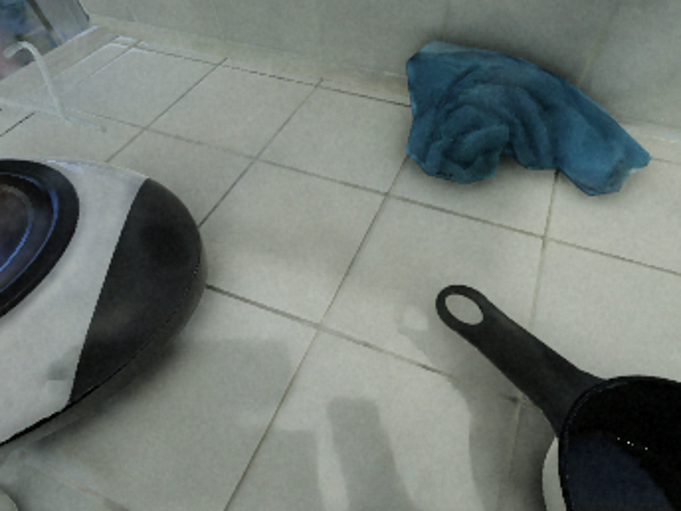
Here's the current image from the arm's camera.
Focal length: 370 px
Give me the depth of the blue cloth at (583, 141).
A) 13 cm
B) 25 cm

B

As seen in the photo, which lies farther from the camera: pixel (642, 48) or pixel (375, 450)?
A) pixel (642, 48)
B) pixel (375, 450)

A

What's the depth of pixel (604, 407) in this frame?
A) 29 cm
B) 8 cm
C) 15 cm

C

Depth of pixel (519, 408) from the viewer?
A) 18 cm
B) 35 cm
C) 137 cm
D) 69 cm

A

What's the distance from my viewpoint to pixel (64, 216)?
A) 20 cm
B) 32 cm
C) 13 cm

A

What's the depth to pixel (454, 250)?
A) 23 cm
B) 12 cm

A

